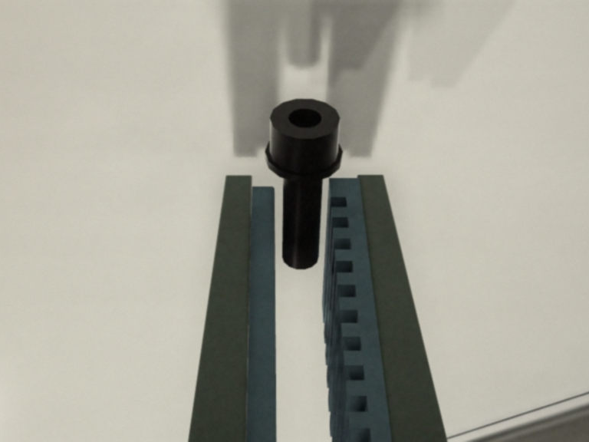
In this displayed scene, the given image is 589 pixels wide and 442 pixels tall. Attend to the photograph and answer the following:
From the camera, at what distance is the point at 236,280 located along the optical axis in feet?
0.34

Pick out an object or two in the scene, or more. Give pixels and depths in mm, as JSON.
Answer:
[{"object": "black screw", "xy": [303, 169], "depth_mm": 105}]

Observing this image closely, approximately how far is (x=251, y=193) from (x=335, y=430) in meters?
0.03

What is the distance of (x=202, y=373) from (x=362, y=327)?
0.02 metres

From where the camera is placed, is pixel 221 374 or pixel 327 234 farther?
pixel 327 234

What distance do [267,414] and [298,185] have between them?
0.03 meters

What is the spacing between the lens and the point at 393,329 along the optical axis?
0.10 m

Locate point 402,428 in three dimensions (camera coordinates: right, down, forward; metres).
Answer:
(0.011, 0.020, 0.088)

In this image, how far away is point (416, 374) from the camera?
9.3 cm

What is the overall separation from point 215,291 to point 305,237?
18 millimetres

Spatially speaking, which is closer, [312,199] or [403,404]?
[403,404]

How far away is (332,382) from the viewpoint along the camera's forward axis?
0.11m

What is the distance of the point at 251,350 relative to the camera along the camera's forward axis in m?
0.10

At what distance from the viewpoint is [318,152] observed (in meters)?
0.10

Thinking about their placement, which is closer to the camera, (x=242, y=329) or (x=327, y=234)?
(x=242, y=329)

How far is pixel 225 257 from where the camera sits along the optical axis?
0.347 feet

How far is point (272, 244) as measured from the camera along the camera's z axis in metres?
0.11

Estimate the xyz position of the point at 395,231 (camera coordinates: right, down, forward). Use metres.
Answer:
(0.012, 0.001, 0.110)
